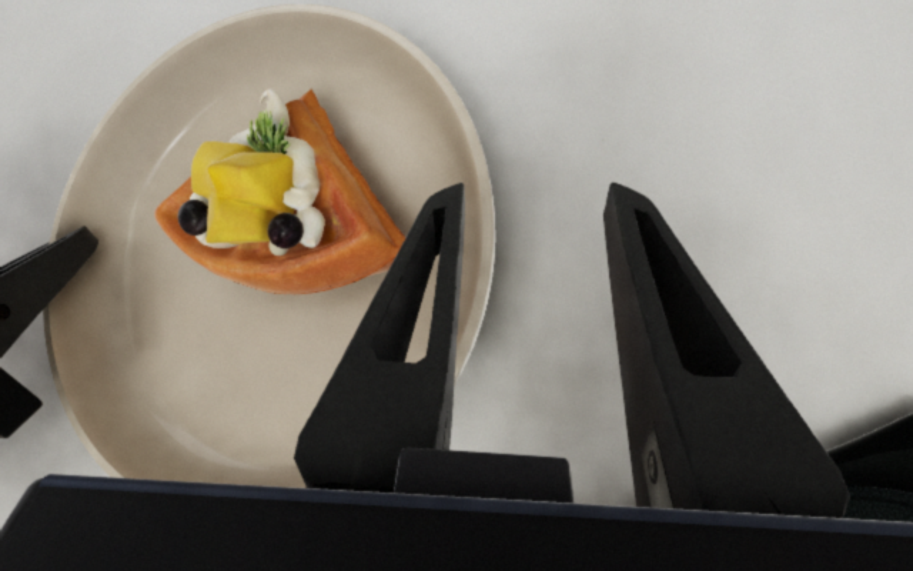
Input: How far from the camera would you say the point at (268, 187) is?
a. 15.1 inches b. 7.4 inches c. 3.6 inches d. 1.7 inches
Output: b
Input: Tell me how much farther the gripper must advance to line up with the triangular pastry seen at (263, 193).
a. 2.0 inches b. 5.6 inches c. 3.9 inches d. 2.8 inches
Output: a
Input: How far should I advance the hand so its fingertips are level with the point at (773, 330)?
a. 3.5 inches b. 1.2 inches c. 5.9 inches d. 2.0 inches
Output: b
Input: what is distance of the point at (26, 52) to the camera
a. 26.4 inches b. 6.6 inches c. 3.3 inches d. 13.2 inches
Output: d
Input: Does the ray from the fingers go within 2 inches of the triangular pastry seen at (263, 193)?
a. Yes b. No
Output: b
